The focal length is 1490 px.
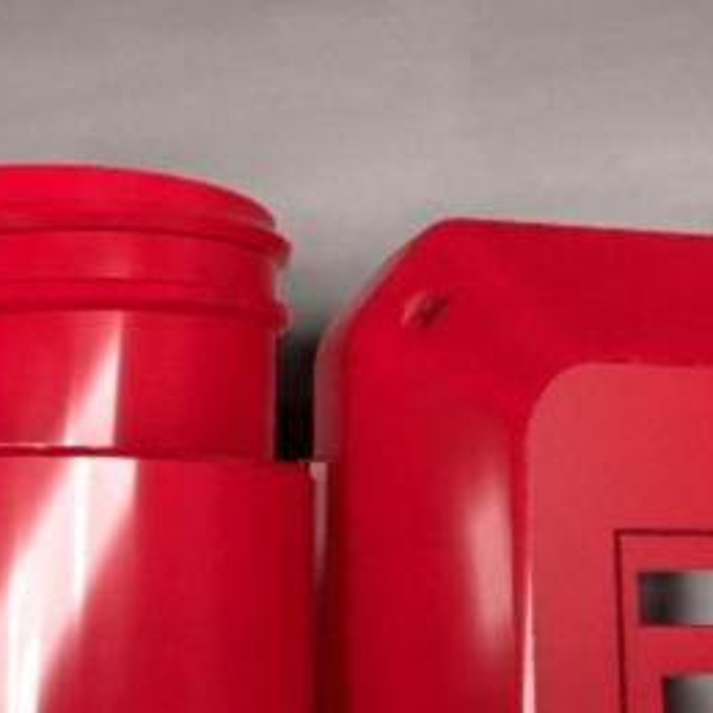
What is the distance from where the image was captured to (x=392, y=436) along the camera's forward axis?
0.09 meters

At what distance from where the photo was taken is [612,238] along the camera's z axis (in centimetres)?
10.2

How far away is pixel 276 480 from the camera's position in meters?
0.09

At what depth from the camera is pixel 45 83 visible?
13.7 centimetres

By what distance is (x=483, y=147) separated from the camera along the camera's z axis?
0.14 metres

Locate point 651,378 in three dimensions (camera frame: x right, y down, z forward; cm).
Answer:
(1.8, 0.1, 9.2)

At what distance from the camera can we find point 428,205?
0.443ft

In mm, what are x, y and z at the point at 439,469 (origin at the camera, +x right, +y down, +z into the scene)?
(5, 7, 91)

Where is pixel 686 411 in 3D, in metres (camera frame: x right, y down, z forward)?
(0.020, 0.003, 0.092)

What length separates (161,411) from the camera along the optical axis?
0.09m

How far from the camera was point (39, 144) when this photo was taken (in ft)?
0.45

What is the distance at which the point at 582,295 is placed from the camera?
9.5 centimetres
